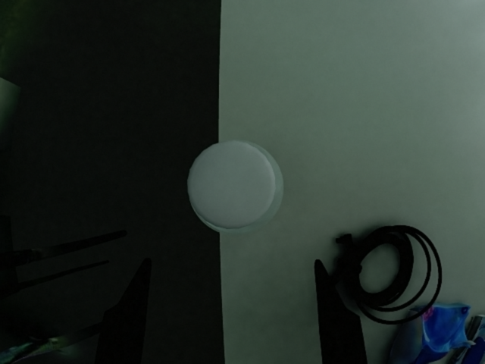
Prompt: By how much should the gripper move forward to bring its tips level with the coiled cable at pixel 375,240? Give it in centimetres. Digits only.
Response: 6.9

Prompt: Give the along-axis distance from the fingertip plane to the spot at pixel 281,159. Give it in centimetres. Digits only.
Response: 14.2

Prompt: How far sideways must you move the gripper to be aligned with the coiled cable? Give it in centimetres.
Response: right by 15.4

